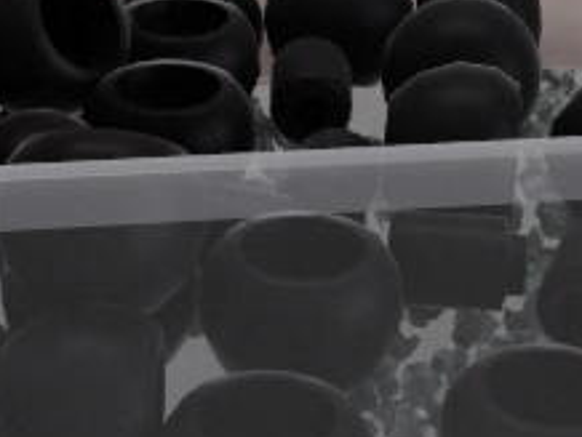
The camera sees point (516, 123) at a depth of 19.0 cm.
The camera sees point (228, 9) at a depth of 21.8 cm.
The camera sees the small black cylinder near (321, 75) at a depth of 21.3 cm.
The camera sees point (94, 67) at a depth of 20.5 cm.
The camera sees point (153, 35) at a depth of 21.1 cm.
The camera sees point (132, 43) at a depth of 21.1 cm.
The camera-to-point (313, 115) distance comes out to 21.9 cm.
